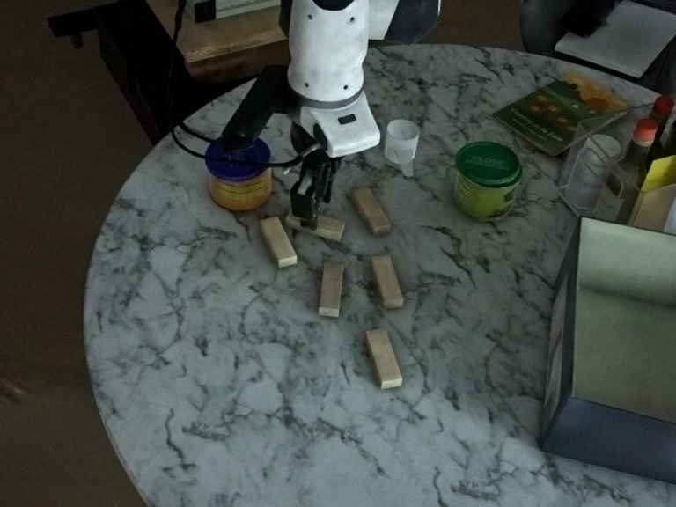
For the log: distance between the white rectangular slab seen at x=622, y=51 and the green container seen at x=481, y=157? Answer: 96 cm.
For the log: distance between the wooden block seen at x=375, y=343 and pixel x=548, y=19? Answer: 127 cm.
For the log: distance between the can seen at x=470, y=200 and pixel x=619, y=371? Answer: 30 cm.
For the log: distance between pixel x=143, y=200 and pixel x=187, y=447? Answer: 39 cm.
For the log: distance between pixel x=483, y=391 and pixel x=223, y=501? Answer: 33 cm.
